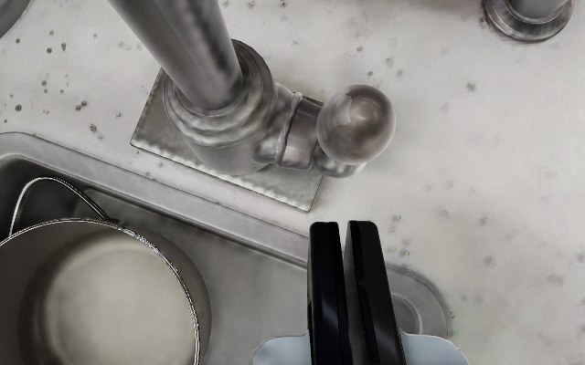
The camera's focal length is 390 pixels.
Check whether the distance from the camera to the tap lever at pixel <334, 152> exceeds 20cm. Return JSON.
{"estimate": false}

i need the depth for pixel <427, 6>
In cm, please. Return JSON.
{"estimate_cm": 20.2}

Give the depth of pixel <537, 15> relative to the camera. In cm, please. Return JSON.
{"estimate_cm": 19.0}

